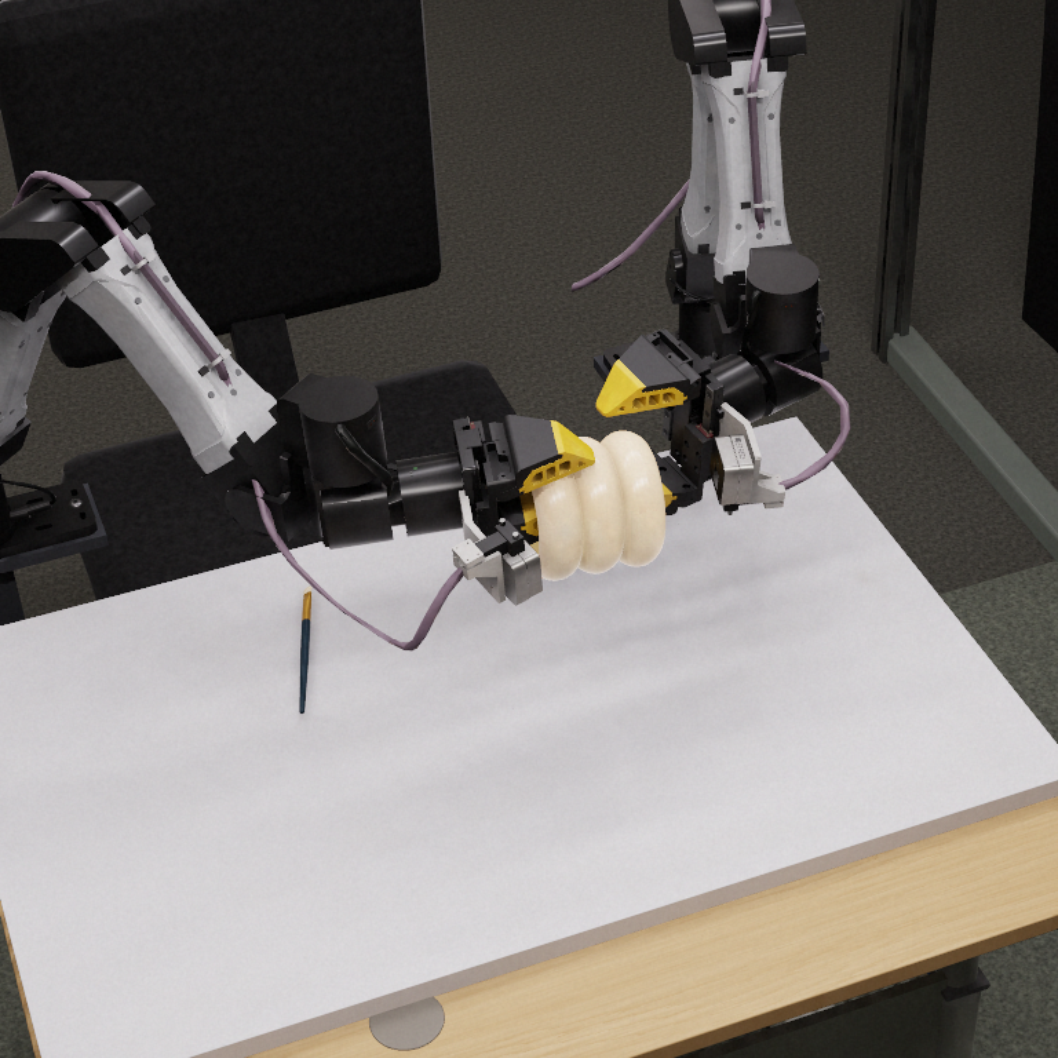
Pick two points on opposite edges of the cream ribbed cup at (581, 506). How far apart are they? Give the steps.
Real size ≈ 9.7 cm
Edges: (536, 514), (663, 492)
Size in the image = √((663 − 536)² + (514 − 492)²) = 129 px
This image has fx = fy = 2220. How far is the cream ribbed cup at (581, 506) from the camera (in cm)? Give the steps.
Depth = focal length × real size ÷ size in the image = 2220 × 9.7 ÷ 129 = 166.9 cm
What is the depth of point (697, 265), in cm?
199.2
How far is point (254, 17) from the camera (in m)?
2.199
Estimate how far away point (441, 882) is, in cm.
164.6
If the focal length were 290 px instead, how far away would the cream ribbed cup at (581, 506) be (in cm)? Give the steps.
Depth = focal length × real size ÷ size in the image = 290 × 9.7 ÷ 129 = 21.8 cm
